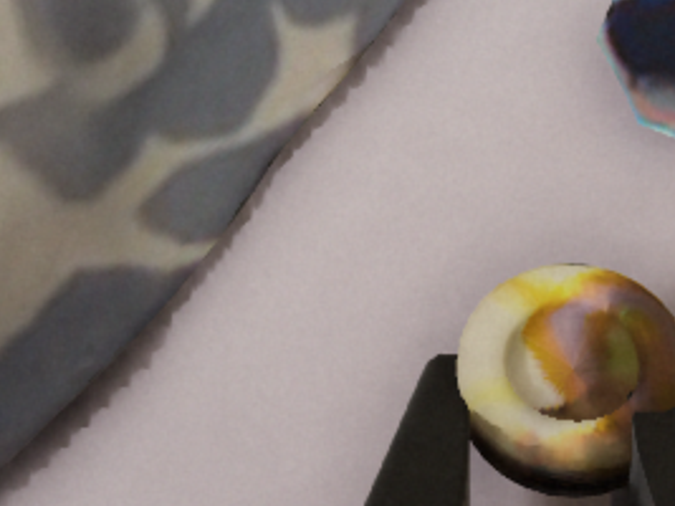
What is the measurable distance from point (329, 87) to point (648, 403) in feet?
0.185

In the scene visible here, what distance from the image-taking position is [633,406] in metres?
0.122

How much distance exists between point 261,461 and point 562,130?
45 mm

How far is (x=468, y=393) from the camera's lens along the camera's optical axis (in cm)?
12.5

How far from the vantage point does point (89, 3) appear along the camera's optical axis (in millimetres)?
162

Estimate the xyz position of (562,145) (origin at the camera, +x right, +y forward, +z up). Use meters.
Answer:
(0.023, 0.164, 0.011)

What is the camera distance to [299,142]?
6.54 inches

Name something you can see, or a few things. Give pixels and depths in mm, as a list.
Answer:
- small round trinket [557,330]: 129 mm

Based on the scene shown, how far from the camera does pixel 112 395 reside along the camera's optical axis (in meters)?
0.159

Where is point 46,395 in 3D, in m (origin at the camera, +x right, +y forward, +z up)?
(-0.026, 0.152, -0.013)

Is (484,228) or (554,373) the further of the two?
(484,228)

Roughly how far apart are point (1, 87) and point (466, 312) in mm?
48

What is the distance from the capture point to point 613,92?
0.543ft

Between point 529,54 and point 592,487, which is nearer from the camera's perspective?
point 592,487

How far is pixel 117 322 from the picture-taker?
15.6cm

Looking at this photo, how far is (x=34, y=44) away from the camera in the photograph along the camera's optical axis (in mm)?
156
